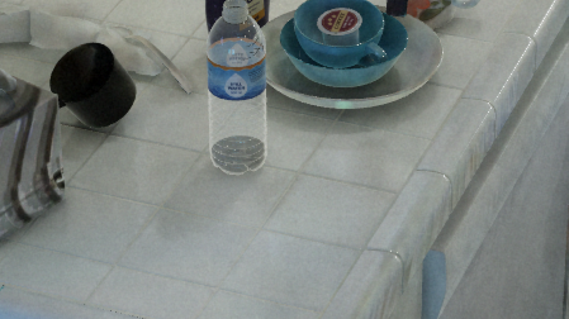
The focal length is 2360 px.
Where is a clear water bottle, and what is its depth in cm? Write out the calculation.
Pixel: (238, 118)
Edges: (208, 87), (266, 86)
Size in pixels = sqrt((266 - 208)**2 + (87 - 86)**2) = 58 px
Actual size ~ 6.0 cm
Distance from the camera = focal length * actual size / size in pixels = 2360 * 6.0 / 58 = 244.1 cm
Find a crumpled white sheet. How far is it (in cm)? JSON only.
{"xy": [60, 34], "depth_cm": 271.3}
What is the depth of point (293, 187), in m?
2.489
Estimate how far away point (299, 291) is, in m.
2.332
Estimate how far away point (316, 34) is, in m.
2.704
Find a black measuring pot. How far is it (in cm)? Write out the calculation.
Pixel: (88, 81)
Edges: (65, 53), (117, 121)
Size in pixels = sqrt((117 - 65)**2 + (121 - 53)**2) = 86 px
Actual size ~ 9.5 cm
Distance from the camera = focal length * actual size / size in pixels = 2360 * 9.5 / 86 = 260.7 cm
